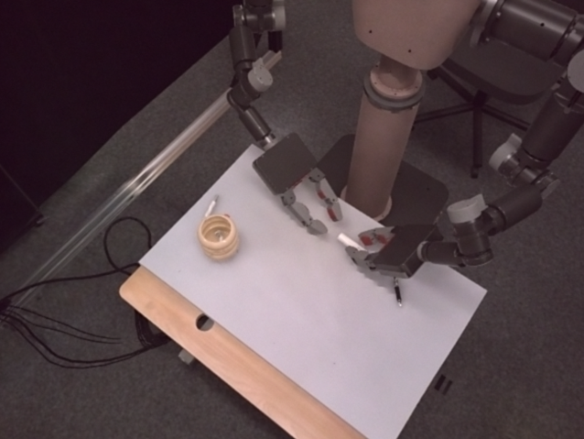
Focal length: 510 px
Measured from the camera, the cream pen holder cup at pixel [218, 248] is 1.32 m away.
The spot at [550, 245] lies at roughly 2.10 m from the camera.
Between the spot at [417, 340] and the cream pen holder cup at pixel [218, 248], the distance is 0.56 m.
